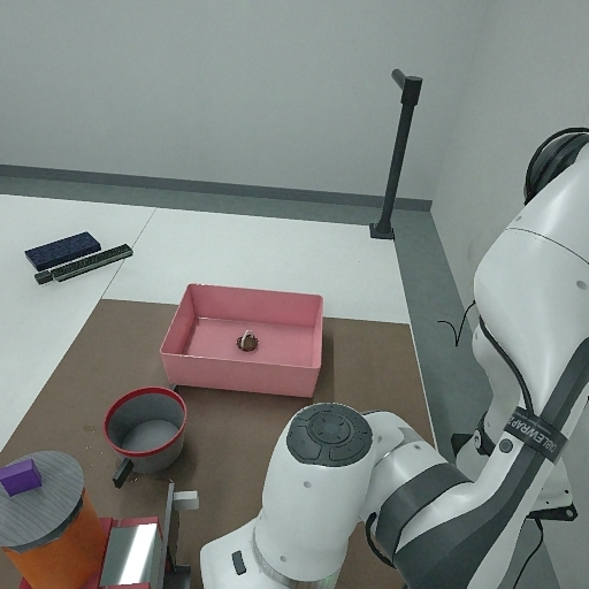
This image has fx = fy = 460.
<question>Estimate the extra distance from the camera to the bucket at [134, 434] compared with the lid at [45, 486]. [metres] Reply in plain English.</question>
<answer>0.440 metres, approximately.</answer>
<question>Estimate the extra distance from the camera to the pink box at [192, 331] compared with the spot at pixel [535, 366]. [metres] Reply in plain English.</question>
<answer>0.706 metres, approximately.</answer>
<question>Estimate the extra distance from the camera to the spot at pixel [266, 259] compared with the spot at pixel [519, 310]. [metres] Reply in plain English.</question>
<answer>0.958 metres, approximately.</answer>
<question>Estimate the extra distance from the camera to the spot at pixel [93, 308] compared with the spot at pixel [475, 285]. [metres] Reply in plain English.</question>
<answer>0.690 metres, approximately.</answer>
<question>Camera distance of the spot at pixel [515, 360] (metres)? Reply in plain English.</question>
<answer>Depth: 0.393 metres.</answer>
